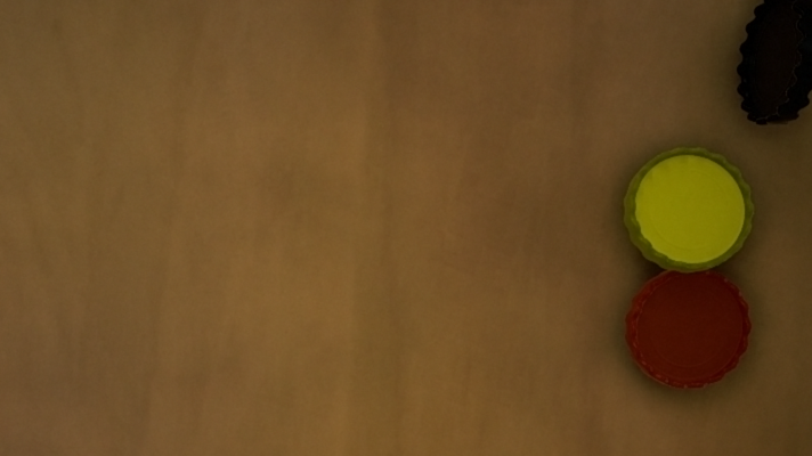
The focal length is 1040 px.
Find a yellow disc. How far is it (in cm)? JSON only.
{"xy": [703, 217], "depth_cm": 26.2}
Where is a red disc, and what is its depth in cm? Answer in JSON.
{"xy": [711, 316], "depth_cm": 26.9}
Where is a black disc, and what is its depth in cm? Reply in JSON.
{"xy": [793, 54], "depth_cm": 24.2}
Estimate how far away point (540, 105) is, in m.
0.265
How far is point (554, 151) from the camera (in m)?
0.267
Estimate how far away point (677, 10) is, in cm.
26.4
